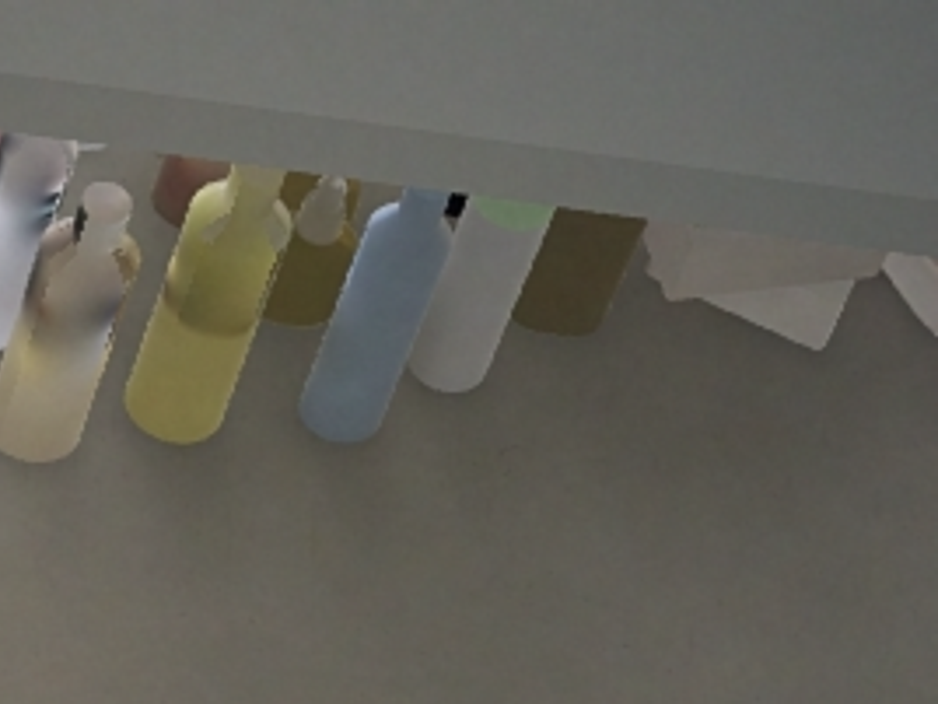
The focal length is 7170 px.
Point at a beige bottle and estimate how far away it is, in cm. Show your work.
Location: (75, 323)
Opposite edges: (21, 305), (115, 337)
Size in pixels = sqrt((115 - 21)**2 + (337 - 305)**2) = 99 px
Physical size ~ 5.5 cm
Distance = focal length * physical size / size in pixels = 7170 * 5.5 / 99 = 398.3 cm
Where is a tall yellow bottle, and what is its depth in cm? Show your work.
Location: (208, 334)
Opposite edges: (162, 283), (258, 317)
Size in pixels = sqrt((258 - 162)**2 + (317 - 283)**2) = 102 px
Physical size ~ 5.7 cm
Distance = focal length * physical size / size in pixels = 7170 * 5.7 / 102 = 400.7 cm
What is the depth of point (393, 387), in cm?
407.4
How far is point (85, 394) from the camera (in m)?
4.008
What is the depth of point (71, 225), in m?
3.915
